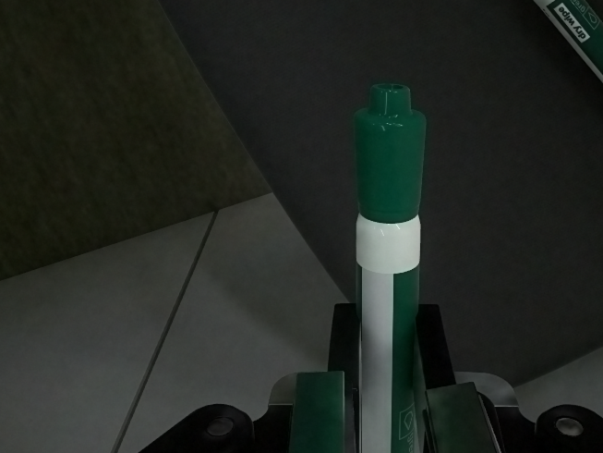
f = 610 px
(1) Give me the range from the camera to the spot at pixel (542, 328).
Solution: 34.0 cm from the camera.
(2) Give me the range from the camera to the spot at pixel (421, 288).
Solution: 34.2 cm from the camera.
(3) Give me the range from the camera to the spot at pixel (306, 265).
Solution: 79.0 cm from the camera.
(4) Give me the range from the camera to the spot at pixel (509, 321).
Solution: 34.1 cm from the camera.
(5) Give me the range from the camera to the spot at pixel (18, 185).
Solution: 113.6 cm from the camera.
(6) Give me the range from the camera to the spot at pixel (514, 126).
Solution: 30.5 cm from the camera.
